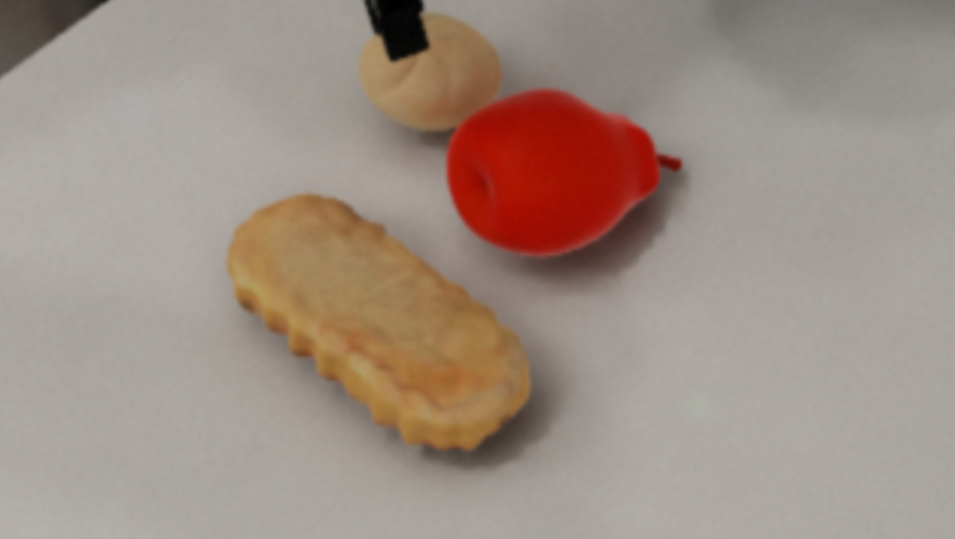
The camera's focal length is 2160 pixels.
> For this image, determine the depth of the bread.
892 mm
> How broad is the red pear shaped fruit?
81 mm
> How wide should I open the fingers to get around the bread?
64 mm
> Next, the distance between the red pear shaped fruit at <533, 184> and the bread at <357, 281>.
84 mm
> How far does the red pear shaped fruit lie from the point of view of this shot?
895 mm
